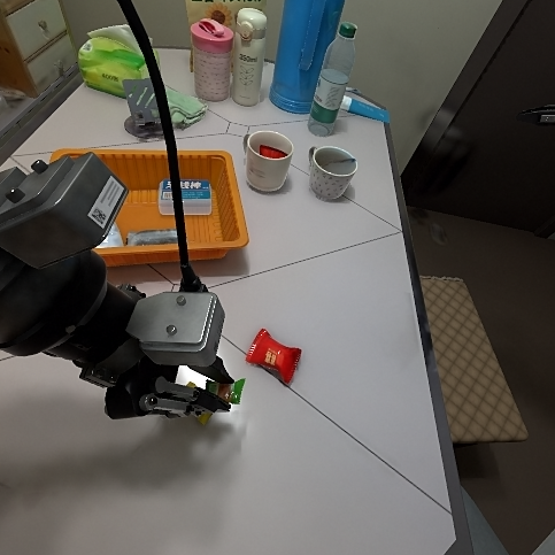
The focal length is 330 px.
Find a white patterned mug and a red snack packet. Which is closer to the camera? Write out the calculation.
White patterned mug: at (323, 175), depth ≈ 57.8 cm
Red snack packet: at (261, 351), depth ≈ 41.1 cm
Compare the depths: 41.1 < 57.8
Closer to the camera: red snack packet
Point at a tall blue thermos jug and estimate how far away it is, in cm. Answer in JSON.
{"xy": [318, 1], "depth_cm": 58.4}
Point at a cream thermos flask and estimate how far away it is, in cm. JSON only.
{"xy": [251, 81], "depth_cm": 71.8}
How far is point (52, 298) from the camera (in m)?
0.171
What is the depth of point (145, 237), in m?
0.475
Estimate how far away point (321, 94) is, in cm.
67.8
